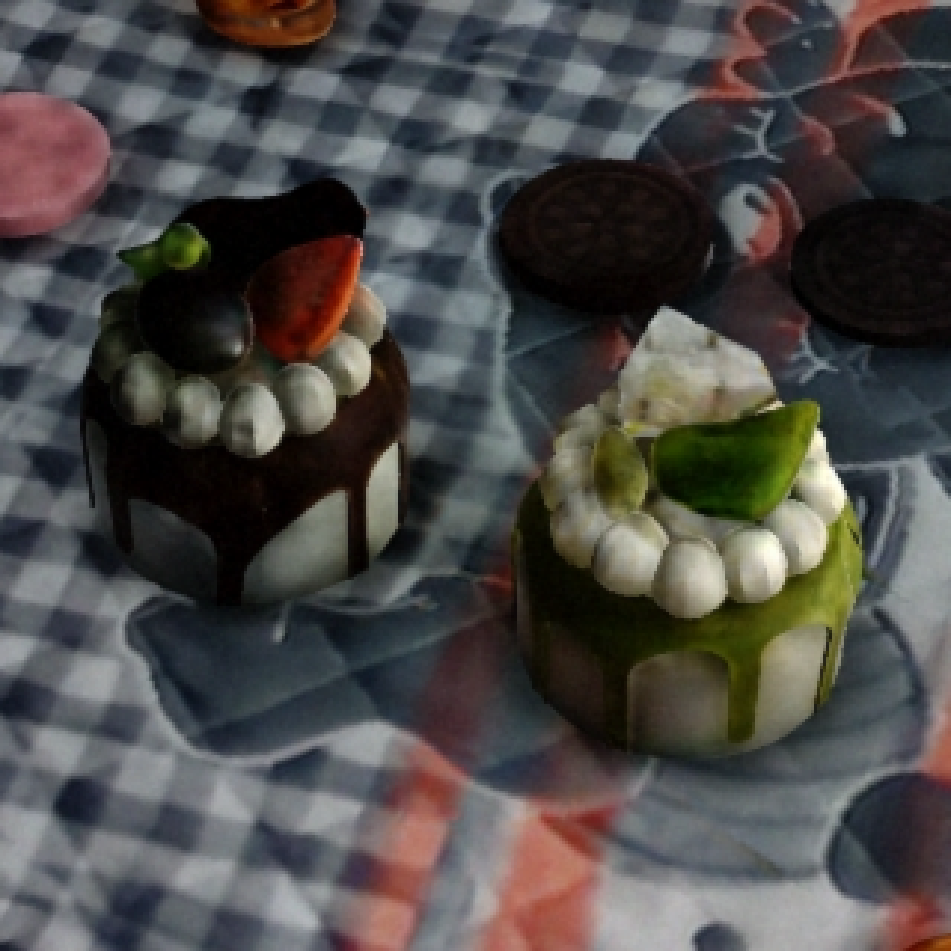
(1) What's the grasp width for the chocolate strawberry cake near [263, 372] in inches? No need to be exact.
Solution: 3 inches
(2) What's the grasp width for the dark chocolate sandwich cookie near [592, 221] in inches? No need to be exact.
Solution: 2 inches
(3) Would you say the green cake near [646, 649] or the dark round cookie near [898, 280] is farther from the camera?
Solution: the dark round cookie
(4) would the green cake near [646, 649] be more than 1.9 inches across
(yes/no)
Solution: yes
